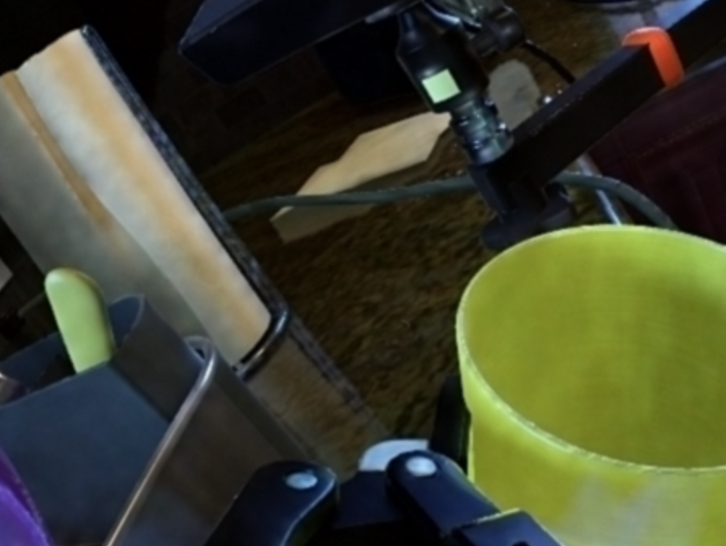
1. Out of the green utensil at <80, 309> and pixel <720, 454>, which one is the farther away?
The green utensil at <80, 309>.
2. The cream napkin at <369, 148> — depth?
Approx. 82.3 centimetres.
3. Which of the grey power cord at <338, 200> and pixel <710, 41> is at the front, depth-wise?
Pixel <710, 41>.
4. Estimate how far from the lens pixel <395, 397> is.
Approx. 42.9 centimetres.
